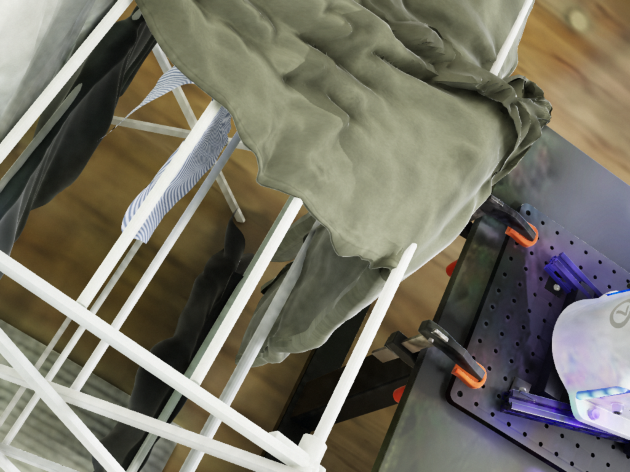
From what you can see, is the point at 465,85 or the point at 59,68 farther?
the point at 59,68

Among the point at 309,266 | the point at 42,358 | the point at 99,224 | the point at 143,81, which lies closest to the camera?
the point at 309,266

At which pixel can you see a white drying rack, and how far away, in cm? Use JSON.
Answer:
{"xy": [292, 455], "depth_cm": 81.5}

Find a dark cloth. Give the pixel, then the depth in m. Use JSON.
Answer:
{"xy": [186, 343], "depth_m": 1.607}

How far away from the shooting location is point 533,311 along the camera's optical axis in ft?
4.33

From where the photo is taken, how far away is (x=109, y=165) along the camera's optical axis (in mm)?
1963

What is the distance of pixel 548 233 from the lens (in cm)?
137.1

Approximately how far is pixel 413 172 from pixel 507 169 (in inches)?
5.28

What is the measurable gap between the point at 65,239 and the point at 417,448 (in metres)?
0.93

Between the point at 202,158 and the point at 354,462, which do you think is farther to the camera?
the point at 354,462

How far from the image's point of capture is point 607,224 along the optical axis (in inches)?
56.60

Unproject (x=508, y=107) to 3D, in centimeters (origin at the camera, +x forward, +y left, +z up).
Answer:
(94.6, -17.9, 11.9)

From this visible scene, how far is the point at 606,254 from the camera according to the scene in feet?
4.66

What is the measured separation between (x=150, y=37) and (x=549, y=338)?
2.241ft

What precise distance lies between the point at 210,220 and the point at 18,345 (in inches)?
17.74

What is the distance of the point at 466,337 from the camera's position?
1280mm

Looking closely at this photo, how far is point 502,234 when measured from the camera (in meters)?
1.35

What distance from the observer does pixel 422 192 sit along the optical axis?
92.8cm

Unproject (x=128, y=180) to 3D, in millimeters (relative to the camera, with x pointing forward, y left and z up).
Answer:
(1971, 360, 106)
